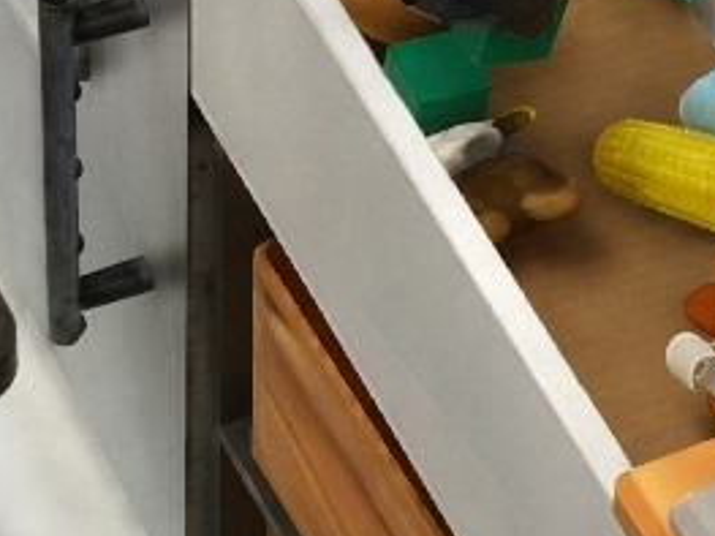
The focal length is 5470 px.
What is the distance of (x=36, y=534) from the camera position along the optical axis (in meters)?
2.454

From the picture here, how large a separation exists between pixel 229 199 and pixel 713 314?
275 millimetres

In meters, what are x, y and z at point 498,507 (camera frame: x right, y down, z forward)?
(0.049, 0.082, 1.885)

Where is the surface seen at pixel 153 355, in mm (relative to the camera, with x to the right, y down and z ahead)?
(-85, 36, 2267)

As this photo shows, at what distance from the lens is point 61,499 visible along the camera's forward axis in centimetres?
246.7

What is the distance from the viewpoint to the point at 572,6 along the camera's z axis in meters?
2.022

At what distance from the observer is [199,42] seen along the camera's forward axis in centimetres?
204.1

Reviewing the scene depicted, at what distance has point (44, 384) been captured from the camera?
2.509 m

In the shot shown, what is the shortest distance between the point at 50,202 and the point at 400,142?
33.2 centimetres

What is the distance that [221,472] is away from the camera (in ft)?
7.384

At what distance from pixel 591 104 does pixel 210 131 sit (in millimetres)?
176

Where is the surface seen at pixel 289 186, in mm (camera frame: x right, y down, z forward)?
(-25, -30, 1993)

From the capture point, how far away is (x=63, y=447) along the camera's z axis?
2486mm

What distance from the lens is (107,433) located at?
7.848 ft

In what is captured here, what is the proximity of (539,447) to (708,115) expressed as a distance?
0.177 metres

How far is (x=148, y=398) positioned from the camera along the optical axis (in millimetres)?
2300
